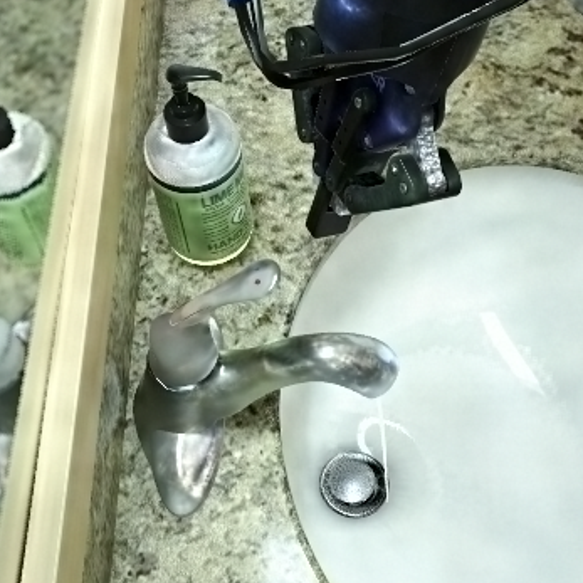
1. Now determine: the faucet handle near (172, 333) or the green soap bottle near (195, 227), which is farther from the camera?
the green soap bottle
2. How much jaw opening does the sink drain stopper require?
3.6 cm
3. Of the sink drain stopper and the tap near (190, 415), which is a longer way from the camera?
the sink drain stopper
